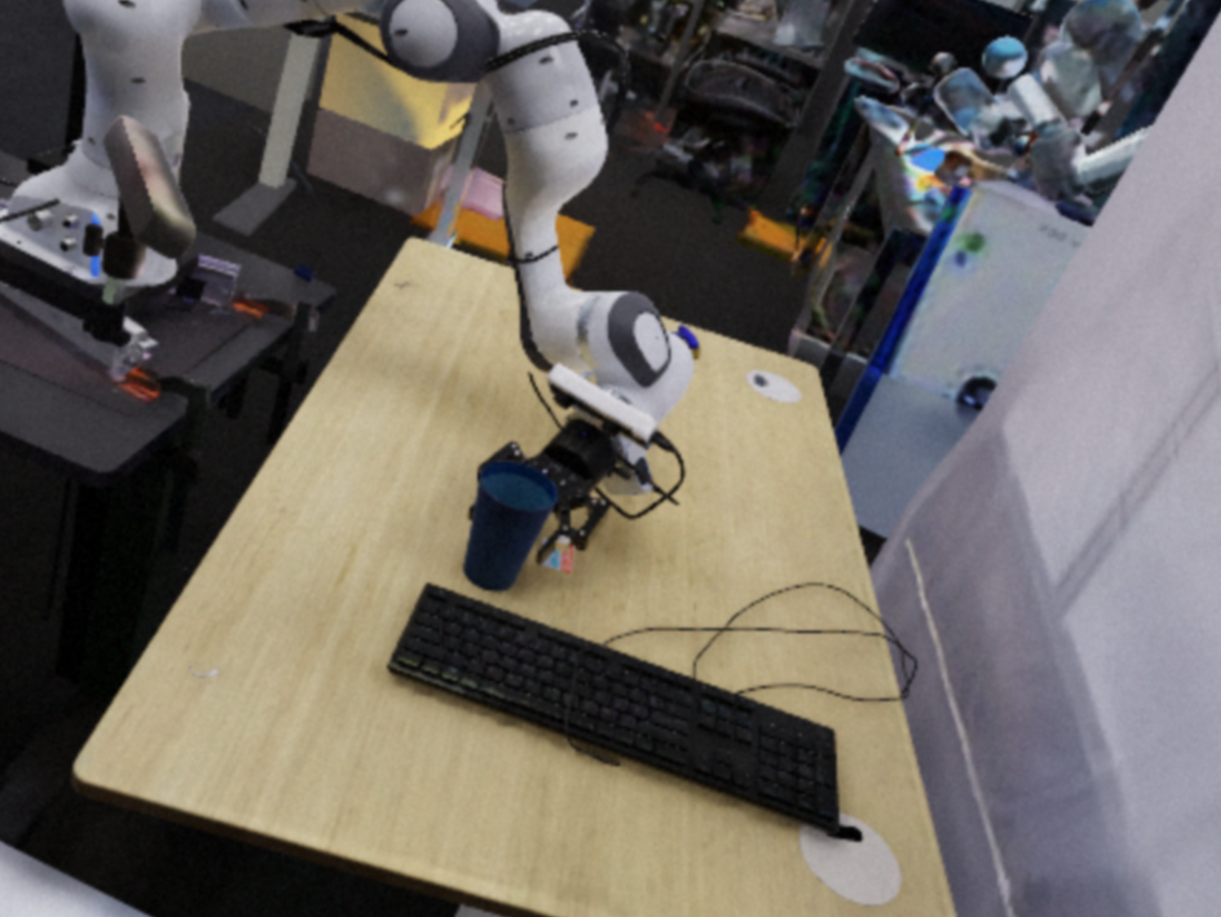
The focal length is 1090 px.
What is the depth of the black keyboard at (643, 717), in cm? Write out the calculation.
Actual span ≈ 44.1 cm
Edges: (403, 630), (838, 789)
Span in pixels = √((838 - 403)² + (789 - 630)²) = 463 px
Depth = focal length · actual span / span in pixels = 1090 · 44.1 / 463 = 103.8 cm
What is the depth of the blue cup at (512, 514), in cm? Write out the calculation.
Actual span ≈ 13.8 cm
Edges: (497, 592), (522, 465)
Span in pixels = √((522 - 497)² + (592 - 465)²) = 129 px
Depth = focal length · actual span / span in pixels = 1090 · 13.8 / 129 = 116.6 cm
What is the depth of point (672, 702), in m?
1.076
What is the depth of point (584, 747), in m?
1.022
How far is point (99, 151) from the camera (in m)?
1.243
